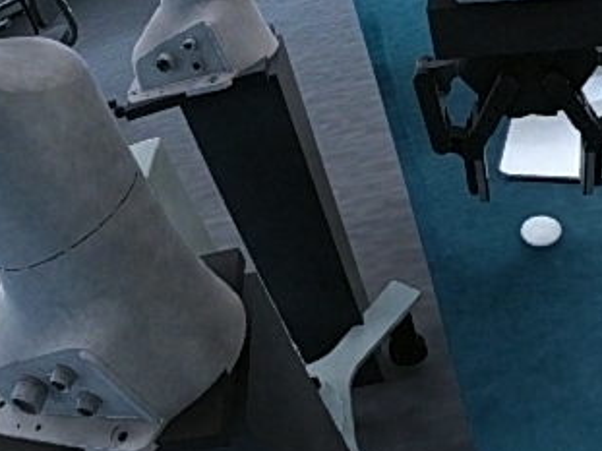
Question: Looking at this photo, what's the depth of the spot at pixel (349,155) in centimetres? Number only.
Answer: 184.7

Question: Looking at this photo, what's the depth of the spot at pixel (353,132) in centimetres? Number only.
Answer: 194.5

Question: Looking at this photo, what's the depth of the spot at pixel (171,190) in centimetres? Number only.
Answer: 63.2

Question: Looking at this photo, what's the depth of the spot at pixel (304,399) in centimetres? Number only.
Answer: 52.3

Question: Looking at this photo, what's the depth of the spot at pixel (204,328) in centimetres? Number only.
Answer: 37.2

